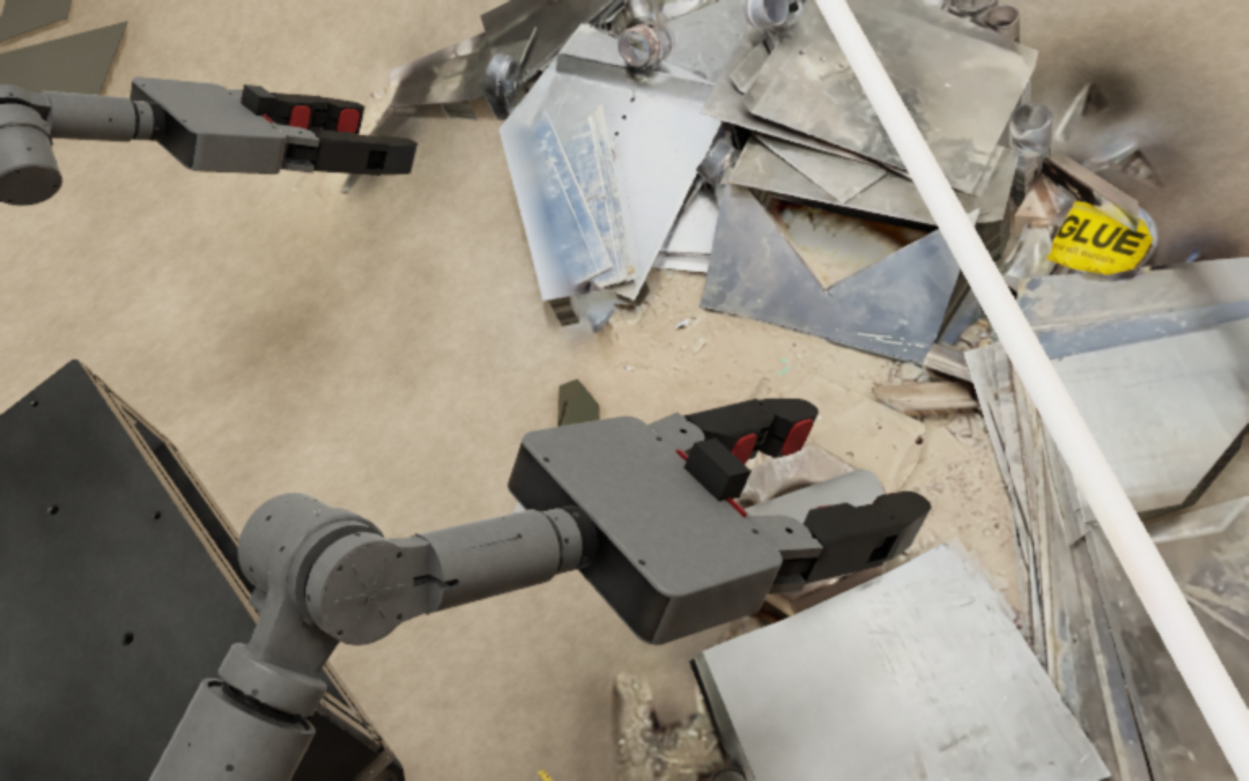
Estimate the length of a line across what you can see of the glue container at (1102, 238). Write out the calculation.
Physical size ≈ 12.4 cm
Edges: (1057, 234), (1156, 244)
Apparent size = √((1156 − 1057)² + (244 − 234)²) = 100 px
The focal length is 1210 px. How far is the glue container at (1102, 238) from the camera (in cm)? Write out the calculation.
Depth = focal length × physical size / apparent size = 1210 × 12.4 / 100 = 150.0 cm
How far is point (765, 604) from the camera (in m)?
1.351
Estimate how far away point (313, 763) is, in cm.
104.1
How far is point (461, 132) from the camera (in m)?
1.926
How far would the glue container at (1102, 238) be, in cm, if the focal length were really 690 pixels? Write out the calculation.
Depth = focal length × physical size / apparent size = 690 × 12.4 / 100 = 85.6 cm
